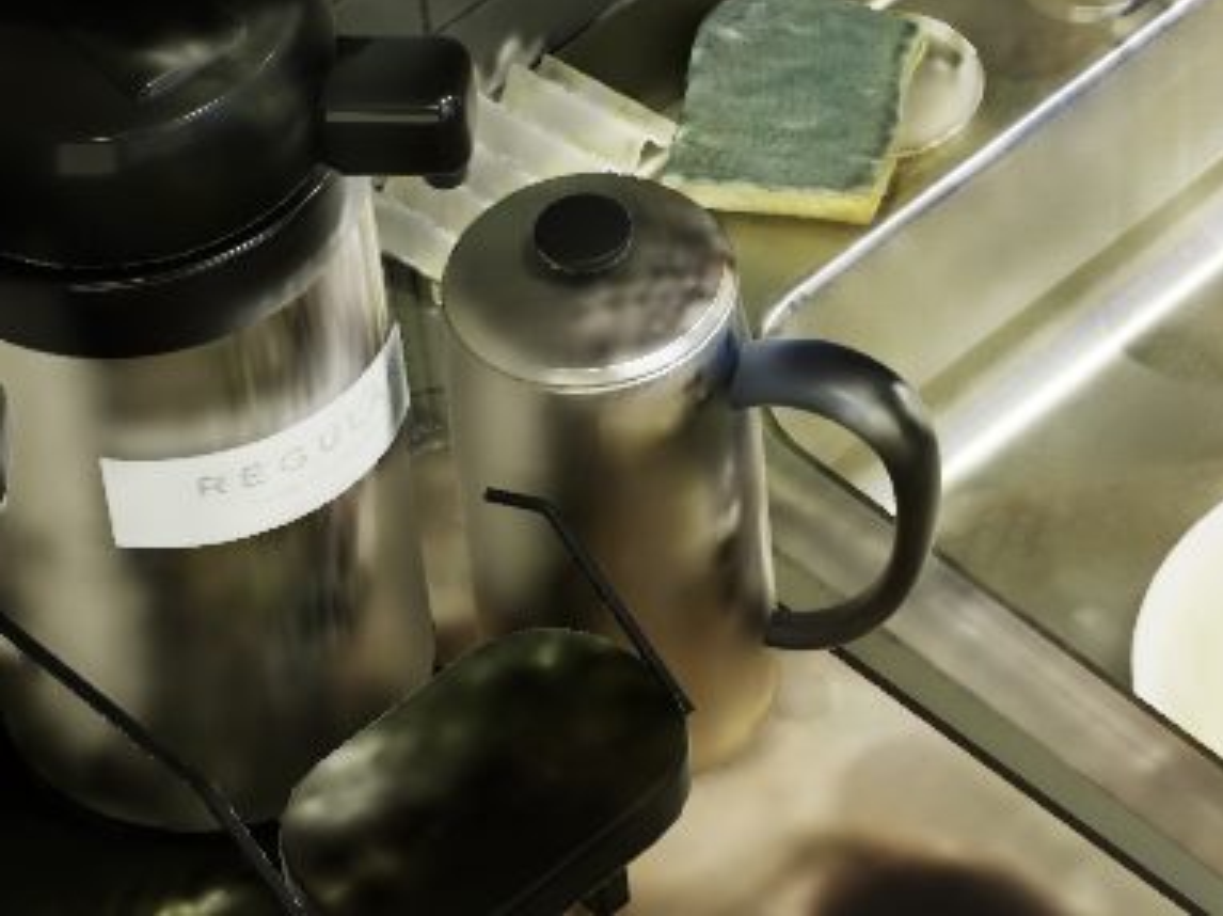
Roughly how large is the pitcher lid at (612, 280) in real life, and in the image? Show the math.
True size ≈ 9.5 cm
Opposite edges: (441, 280), (733, 280)
Size in pixels = 733 − 441 = 292 px
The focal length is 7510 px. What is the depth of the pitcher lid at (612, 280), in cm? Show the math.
Depth = focal length × true size / size in pixels = 7510 × 9.5 / 292 = 244.3 cm
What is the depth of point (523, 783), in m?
2.420
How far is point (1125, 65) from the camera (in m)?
2.822
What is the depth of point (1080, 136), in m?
2.822
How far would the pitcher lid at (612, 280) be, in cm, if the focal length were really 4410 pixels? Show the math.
Depth = focal length × true size / size in pixels = 4410 × 9.5 / 292 = 143.5 cm
